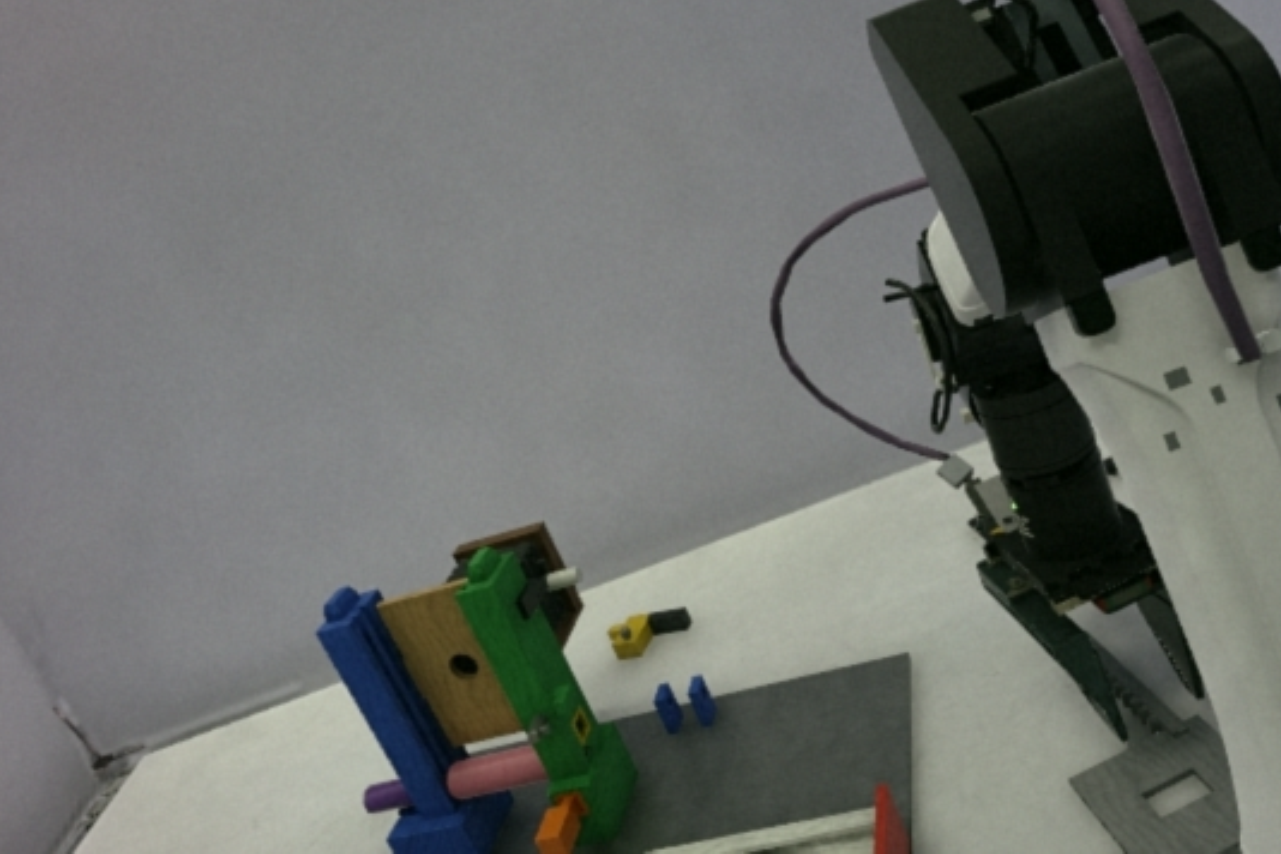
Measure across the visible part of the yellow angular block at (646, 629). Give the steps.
Real size ≈ 6.8 cm
Edge pixels: (614, 649), (685, 608)
Apparent size = sqrt((685 - 614)^2 + (649 - 608)^2) = 82 px
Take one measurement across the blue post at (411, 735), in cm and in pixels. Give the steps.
Real size ≈ 16.8 cm
Edge pixels: (344, 588), (448, 815)
Apparent size = sqrt((448 - 344)^2 + (815 - 588)^2) = 250 px
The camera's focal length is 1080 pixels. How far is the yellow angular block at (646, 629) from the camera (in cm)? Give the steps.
Depth = focal length * real size / apparent size = 1080 * 6.8 / 82 = 89.6 cm
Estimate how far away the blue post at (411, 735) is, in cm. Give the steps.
Depth = focal length * real size / apparent size = 1080 * 16.8 / 250 = 72.6 cm
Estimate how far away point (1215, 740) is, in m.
0.593
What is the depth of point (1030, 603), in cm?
62.4
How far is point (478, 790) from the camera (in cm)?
70.8
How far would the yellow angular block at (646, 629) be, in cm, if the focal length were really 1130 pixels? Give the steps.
Depth = focal length * real size / apparent size = 1130 * 6.8 / 82 = 93.7 cm
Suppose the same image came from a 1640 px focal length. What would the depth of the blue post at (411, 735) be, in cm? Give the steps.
Depth = focal length * real size / apparent size = 1640 * 16.8 / 250 = 110.2 cm
